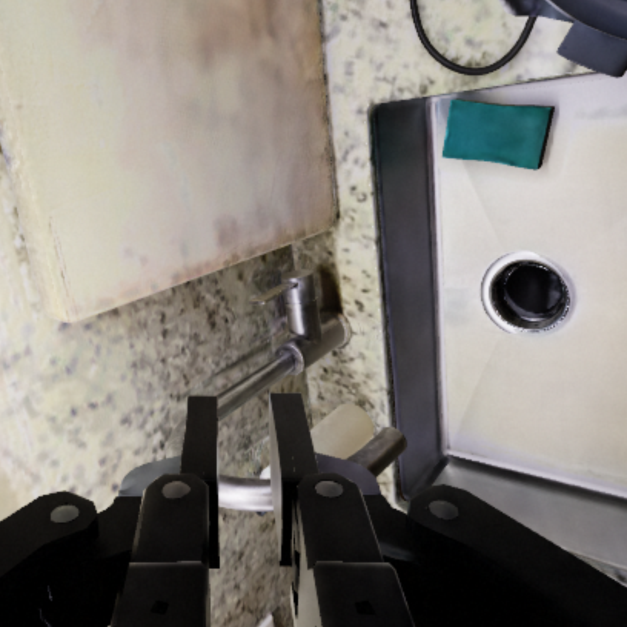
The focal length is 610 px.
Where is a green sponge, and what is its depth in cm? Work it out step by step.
Pixel: (517, 125)
Edge pixels: (447, 125), (548, 138)
Size in the image = √((548 - 447)² + (138 - 125)²) = 102 px
True size ≈ 11.4 cm
Distance from the camera = focal length × true size / size in the image = 610 × 11.4 / 102 = 68.2 cm
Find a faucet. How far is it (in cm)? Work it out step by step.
Pixel: (326, 334)
Edge pixels: (285, 302), (322, 357)
Size in the image = √((322 - 285)² + (357 - 302)²) = 66 px
True size ≈ 8.0 cm
Distance from the camera = focal length × true size / size in the image = 610 × 8.0 / 66 = 73.9 cm
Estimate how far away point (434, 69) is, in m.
0.603
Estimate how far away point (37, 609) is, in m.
0.109
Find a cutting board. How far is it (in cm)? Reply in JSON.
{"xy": [142, 139], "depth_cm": 52.4}
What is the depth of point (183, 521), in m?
0.099
